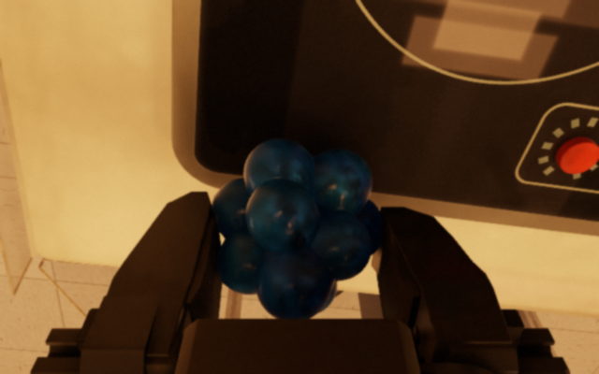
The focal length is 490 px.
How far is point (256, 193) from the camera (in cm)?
10.8
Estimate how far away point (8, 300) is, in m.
1.221
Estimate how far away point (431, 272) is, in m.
0.100
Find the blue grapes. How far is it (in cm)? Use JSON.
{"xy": [327, 239], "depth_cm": 10.9}
